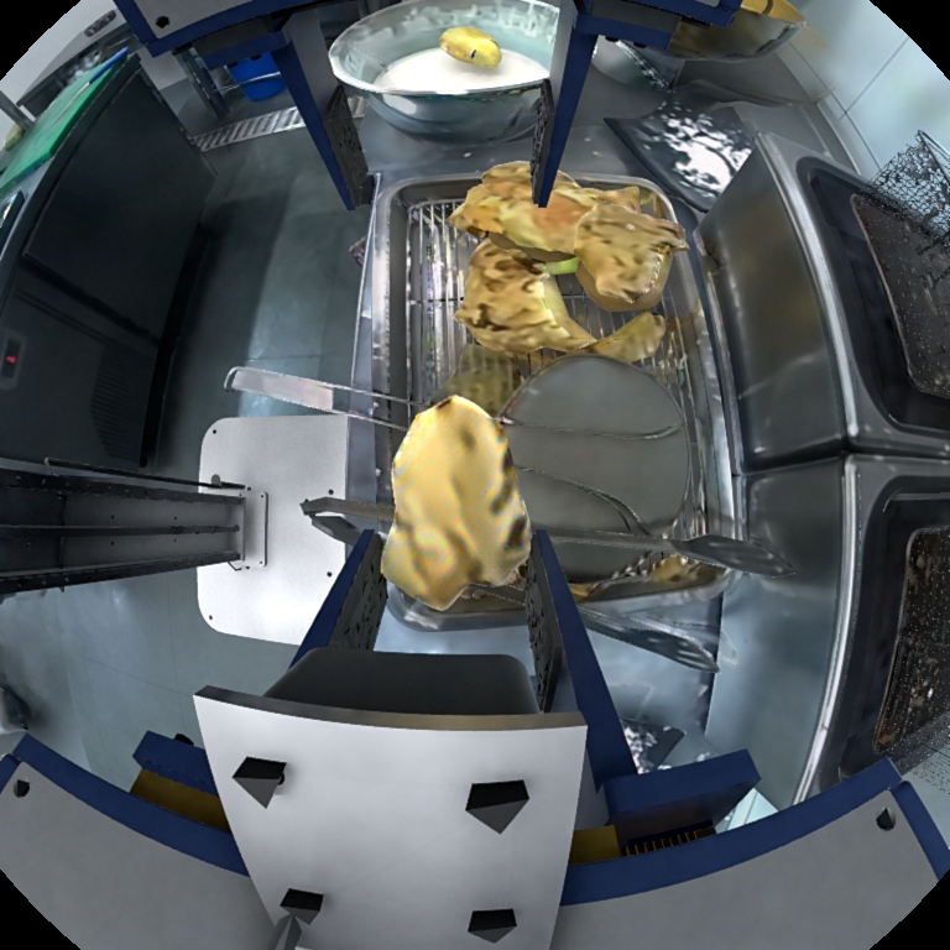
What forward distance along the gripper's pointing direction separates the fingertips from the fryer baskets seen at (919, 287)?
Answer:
Approximately 0.128 m.
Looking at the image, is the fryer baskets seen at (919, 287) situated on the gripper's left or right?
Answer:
Right.
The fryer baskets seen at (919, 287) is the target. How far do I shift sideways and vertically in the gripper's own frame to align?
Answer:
Right by 0.397 m, up by 0.158 m.
